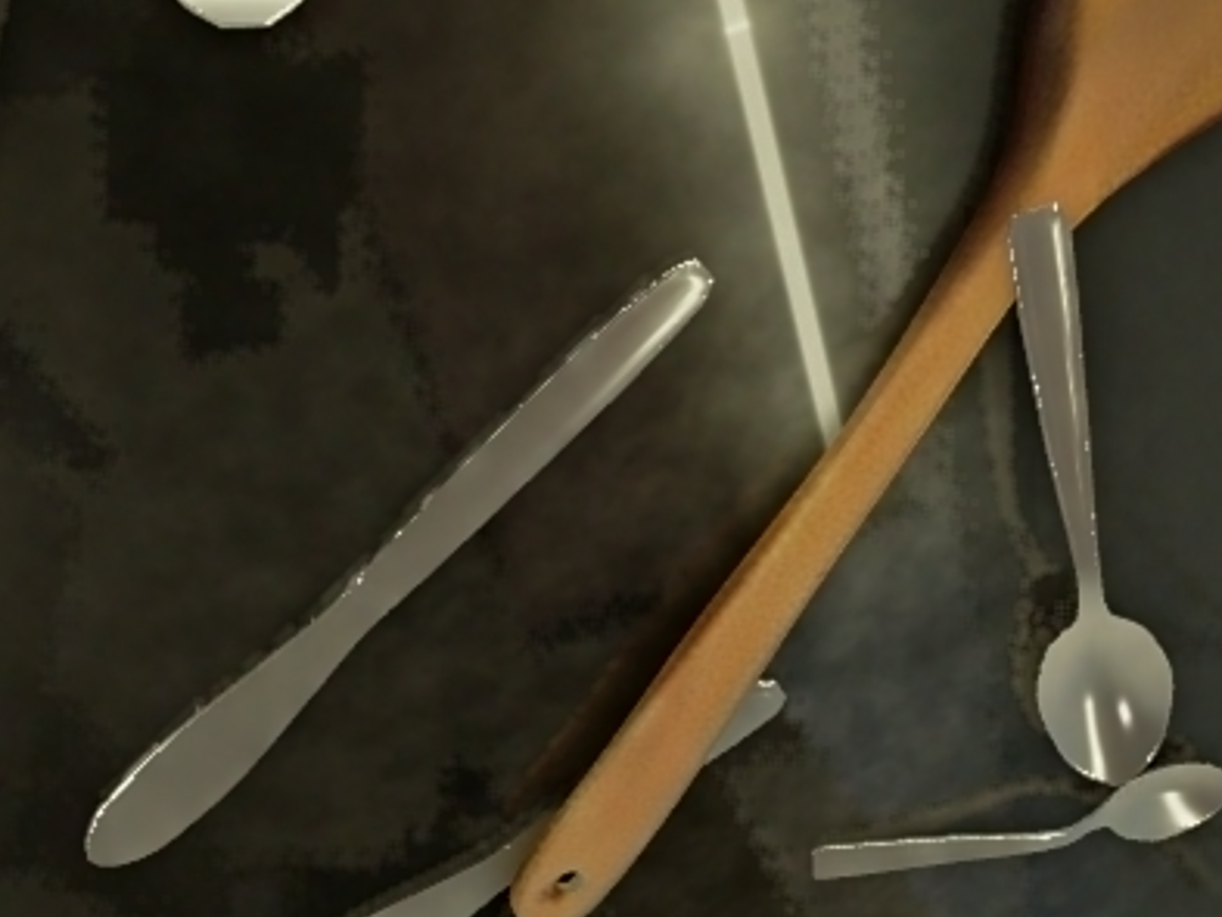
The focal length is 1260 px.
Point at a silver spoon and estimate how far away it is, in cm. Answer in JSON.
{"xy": [1114, 713], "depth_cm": 31.9}
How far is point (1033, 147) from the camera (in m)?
0.260
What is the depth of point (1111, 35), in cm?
25.4
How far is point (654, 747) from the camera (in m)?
0.290
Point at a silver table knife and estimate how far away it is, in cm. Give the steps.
Location: (275, 691)
Edges: (95, 863), (697, 261)
Apparent size = √((697 - 95)² + (863 - 261)²) = 851 px
True size ≈ 19.0 cm
Depth = focal length · true size / apparent size = 1260 · 19.0 / 851 = 28.1 cm
